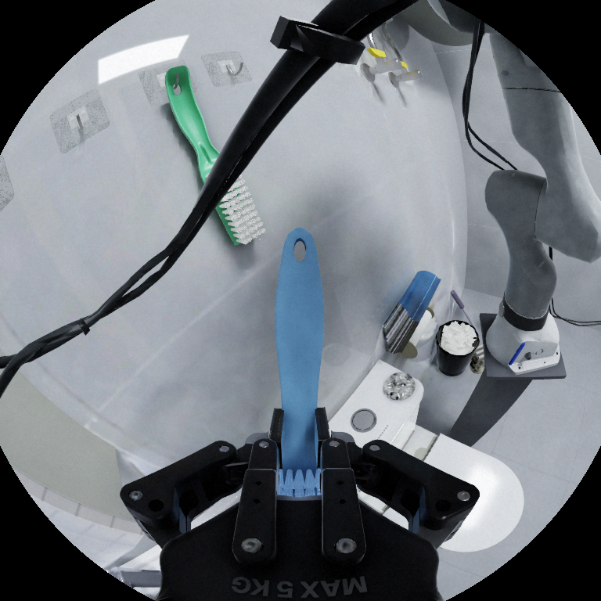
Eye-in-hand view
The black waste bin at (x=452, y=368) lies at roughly 1075 millimeters from the camera.
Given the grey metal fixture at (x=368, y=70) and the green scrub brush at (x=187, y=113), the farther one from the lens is the grey metal fixture.
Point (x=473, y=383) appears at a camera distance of 1041 millimeters.
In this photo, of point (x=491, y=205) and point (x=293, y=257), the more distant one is point (x=491, y=205).
